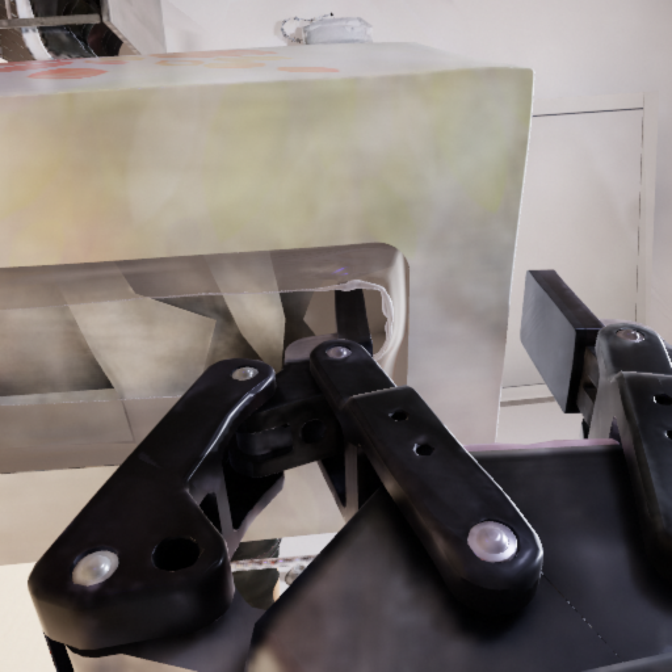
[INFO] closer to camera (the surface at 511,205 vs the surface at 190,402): surface at 190,402
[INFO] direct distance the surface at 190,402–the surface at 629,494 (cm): 7.0
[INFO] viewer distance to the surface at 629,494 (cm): 8.6
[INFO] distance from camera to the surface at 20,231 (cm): 12.6
